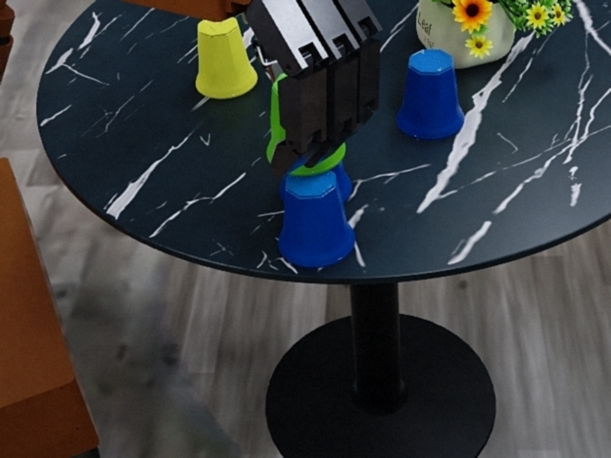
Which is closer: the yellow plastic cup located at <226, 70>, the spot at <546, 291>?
yellow plastic cup located at <226, 70>
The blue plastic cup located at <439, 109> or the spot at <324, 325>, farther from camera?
spot at <324, 325>
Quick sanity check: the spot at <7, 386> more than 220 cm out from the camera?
No
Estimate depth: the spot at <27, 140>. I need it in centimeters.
232
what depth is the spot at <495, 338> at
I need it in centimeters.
174
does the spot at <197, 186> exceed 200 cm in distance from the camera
No
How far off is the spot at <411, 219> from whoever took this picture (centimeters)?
94
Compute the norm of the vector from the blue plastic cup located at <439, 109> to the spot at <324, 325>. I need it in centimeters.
84
